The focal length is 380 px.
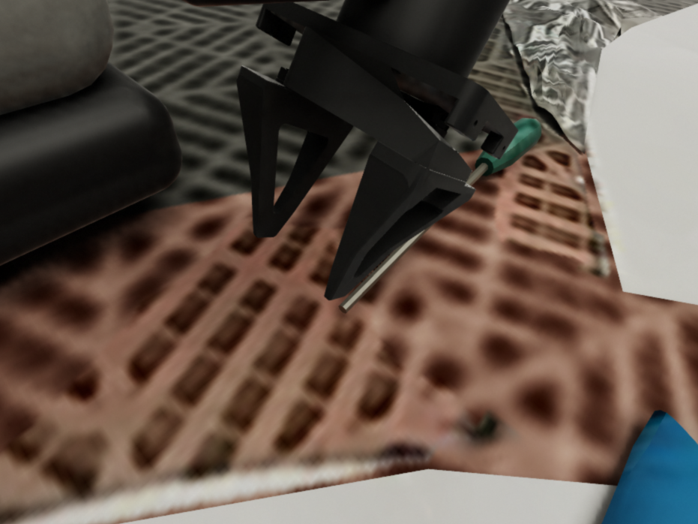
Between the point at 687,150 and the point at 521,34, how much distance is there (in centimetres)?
33.6

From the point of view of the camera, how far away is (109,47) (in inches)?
7.52

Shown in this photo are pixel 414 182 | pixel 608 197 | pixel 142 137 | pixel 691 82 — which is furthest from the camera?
pixel 691 82

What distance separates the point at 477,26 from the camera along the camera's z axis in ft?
0.423

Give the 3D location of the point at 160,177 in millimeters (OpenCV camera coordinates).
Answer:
(-117, -53, 233)

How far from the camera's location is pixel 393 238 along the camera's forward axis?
0.564 ft

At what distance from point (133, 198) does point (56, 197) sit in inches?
1.62

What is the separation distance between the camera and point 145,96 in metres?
0.212

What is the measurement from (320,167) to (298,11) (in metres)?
0.077

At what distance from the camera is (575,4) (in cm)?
69.1

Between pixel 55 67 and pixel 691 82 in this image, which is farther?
pixel 691 82

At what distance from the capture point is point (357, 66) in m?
0.127

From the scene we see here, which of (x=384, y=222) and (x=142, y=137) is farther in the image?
(x=142, y=137)

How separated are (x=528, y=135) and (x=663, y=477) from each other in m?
0.281

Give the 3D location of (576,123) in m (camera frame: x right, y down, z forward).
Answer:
(0.254, -0.155, 0.417)

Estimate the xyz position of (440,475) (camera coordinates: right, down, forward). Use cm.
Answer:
(4.5, 10.4, 18.6)

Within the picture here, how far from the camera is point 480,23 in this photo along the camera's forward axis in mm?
129

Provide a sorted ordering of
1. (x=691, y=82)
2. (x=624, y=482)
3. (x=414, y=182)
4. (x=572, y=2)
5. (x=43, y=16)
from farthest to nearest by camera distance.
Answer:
1. (x=572, y=2)
2. (x=691, y=82)
3. (x=624, y=482)
4. (x=43, y=16)
5. (x=414, y=182)

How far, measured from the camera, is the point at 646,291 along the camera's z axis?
260 millimetres

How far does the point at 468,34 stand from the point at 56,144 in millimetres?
195

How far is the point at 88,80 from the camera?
0.191 m

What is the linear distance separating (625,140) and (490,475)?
1.204ft
